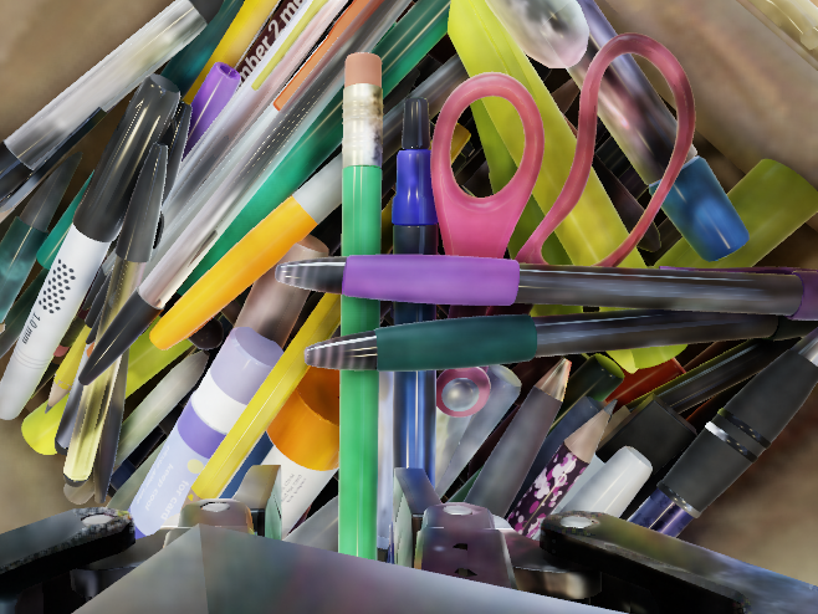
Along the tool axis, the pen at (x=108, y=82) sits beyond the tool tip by 22 millimeters.
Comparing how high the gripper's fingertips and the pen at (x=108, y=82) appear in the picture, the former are lower.
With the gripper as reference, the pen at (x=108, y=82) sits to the left.
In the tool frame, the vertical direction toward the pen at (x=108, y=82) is up.
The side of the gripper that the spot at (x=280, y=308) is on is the left.
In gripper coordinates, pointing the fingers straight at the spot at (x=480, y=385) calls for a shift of 35 millimeters to the right and 27 millimeters up.
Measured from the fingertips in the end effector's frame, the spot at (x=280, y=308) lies 16 millimeters to the left, 46 millimeters up and 31 millimeters forward.
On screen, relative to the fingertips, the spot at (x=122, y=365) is higher.
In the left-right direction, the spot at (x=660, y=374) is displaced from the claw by 84 millimeters to the right.
